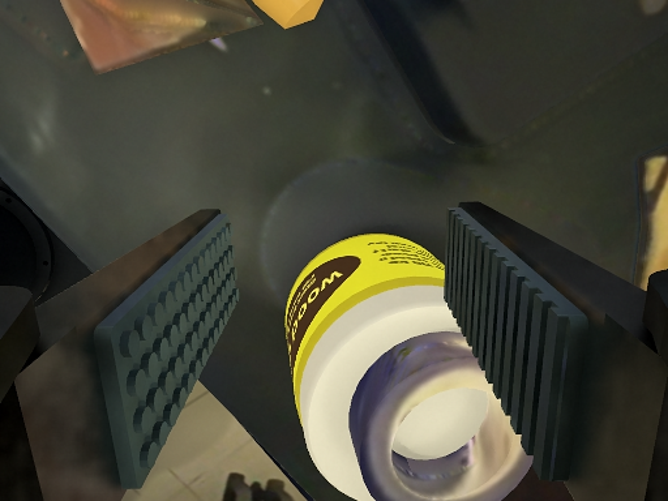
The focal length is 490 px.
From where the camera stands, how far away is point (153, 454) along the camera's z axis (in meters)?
0.062

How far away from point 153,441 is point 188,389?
0.014 metres

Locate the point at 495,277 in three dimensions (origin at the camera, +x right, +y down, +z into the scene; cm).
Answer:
(2.5, 0.4, 7.5)

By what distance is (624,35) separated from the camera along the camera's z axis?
195 mm

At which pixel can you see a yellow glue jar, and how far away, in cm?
(342, 288), 16.5 cm

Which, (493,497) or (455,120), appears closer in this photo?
(493,497)

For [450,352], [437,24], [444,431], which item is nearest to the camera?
[450,352]

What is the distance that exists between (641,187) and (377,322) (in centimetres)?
16.2

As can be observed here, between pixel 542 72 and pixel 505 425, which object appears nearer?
pixel 505 425

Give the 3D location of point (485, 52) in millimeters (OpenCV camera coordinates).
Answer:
(59, -76, 189)

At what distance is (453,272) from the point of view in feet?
0.342

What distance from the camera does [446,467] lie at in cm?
15.3

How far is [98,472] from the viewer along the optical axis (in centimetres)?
5.4

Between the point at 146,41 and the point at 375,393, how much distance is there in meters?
0.145

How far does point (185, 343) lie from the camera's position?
3.00 inches

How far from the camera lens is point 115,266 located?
0.236 feet

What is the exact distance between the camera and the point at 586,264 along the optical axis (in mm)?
67

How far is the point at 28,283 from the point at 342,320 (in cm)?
61.9
